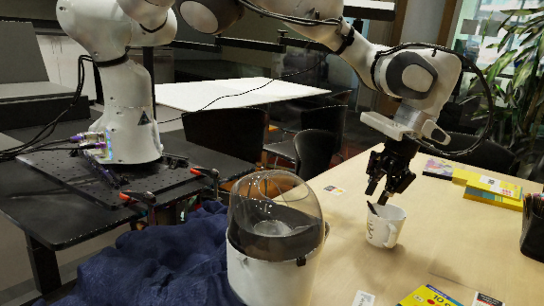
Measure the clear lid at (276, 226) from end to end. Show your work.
Real size ≈ 14.0 cm
Endpoints: (276, 169), (276, 265)
Size in pixels = 265 − 169 = 96 px
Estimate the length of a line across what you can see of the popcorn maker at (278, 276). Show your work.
Real size ≈ 13.9 cm
Endpoints: (227, 263), (313, 286)
Size in pixels = √((313 − 227)² + (286 − 263)²) = 89 px
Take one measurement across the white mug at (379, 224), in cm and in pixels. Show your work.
Real size ≈ 8.5 cm
Endpoints: (366, 224), (402, 226)
Size in pixels = √((402 − 366)² + (226 − 224)²) = 36 px
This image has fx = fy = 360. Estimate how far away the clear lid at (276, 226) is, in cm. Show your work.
Depth = focal length × real size / size in pixels = 360 × 14.0 / 96 = 52.5 cm
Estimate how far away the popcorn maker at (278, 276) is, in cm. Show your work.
Depth = focal length × real size / size in pixels = 360 × 13.9 / 89 = 56.2 cm
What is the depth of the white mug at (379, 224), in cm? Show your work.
Depth = focal length × real size / size in pixels = 360 × 8.5 / 36 = 85.0 cm
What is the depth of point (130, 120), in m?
0.893
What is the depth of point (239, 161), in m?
1.167
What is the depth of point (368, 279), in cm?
78.1
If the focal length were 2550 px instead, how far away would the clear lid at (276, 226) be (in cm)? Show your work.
Depth = focal length × real size / size in pixels = 2550 × 14.0 / 96 = 371.9 cm
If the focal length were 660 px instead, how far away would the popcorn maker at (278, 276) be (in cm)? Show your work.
Depth = focal length × real size / size in pixels = 660 × 13.9 / 89 = 103.1 cm
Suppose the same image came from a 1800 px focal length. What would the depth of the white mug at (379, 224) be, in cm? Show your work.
Depth = focal length × real size / size in pixels = 1800 × 8.5 / 36 = 425.0 cm
